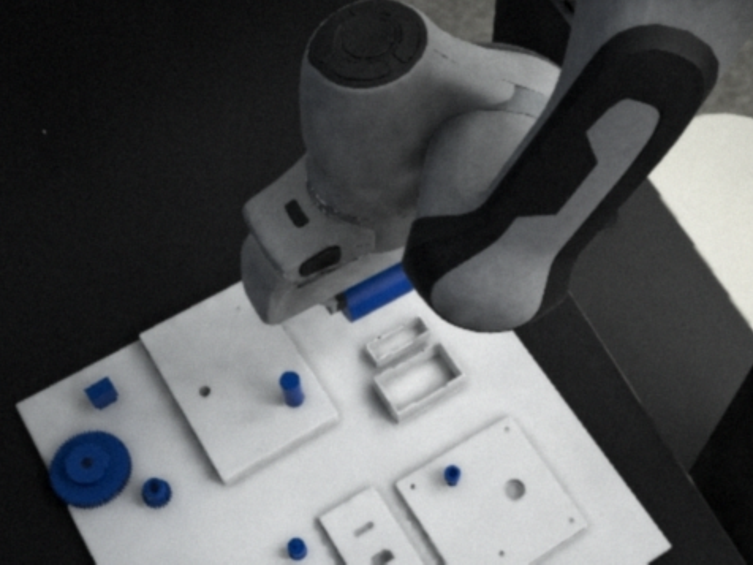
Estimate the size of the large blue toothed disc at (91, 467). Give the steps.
True size ≈ 6.2 cm
Edges: (61, 498), (120, 440)
Apparent size = √((120 − 61)² + (498 − 440)²) = 83 px
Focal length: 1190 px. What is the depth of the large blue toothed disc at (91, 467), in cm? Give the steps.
Depth = focal length × true size ÷ apparent size = 1190 × 6.2 ÷ 83 = 88.9 cm
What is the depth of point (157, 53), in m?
1.156
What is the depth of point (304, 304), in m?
0.869
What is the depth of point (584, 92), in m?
0.568
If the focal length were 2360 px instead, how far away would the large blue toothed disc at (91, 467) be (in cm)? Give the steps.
Depth = focal length × true size ÷ apparent size = 2360 × 6.2 ÷ 83 = 176.3 cm
